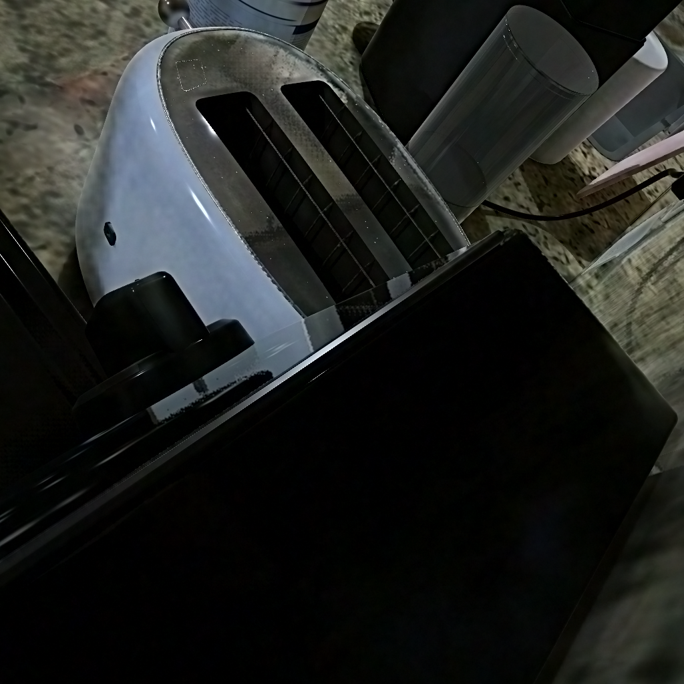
- How far is the translucent coffee maker tank located at (461,137) from where the picture was taken? In cm, please. No need to be exact.
- 47 centimeters
- Estimate how far from the lens the cutting board located at (638,162) is. In cm, please. No need to be exact.
- 80 centimeters
- The cutting board located at (638,162) to the surface at (199,340), how far? In cm, please. No need to be exact.
- 84 centimeters
- How far from the camera would you say the black knob located at (135,339) is? In cm, please. No need to be exact.
- 13 centimeters
- From where this photo was taken, how far away is the surface at (349,281)? In cm, please. No need to be exact.
- 33 centimeters
